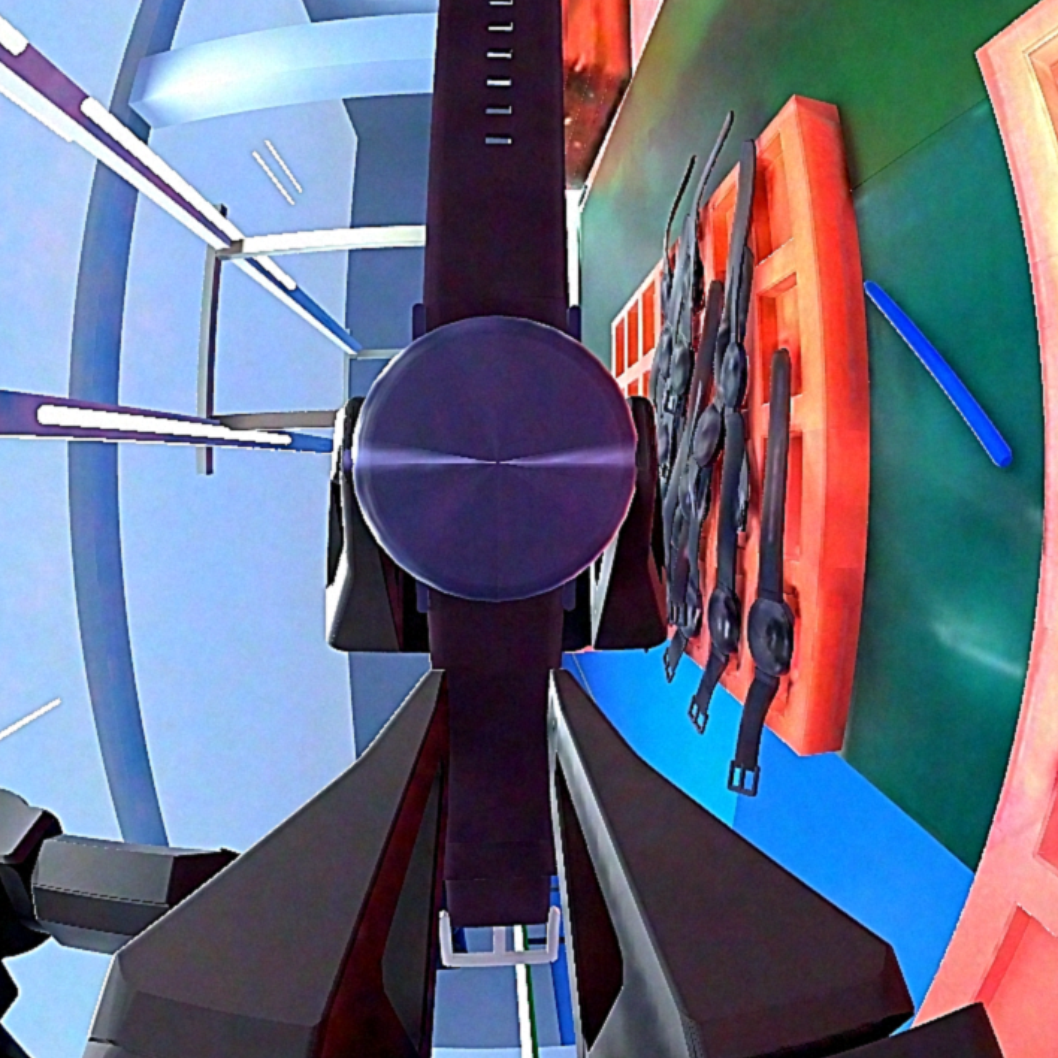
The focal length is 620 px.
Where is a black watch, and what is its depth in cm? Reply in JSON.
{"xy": [496, 553], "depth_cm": 9.8}
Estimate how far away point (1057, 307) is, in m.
0.114
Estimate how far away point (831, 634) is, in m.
0.271
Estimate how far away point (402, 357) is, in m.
0.091
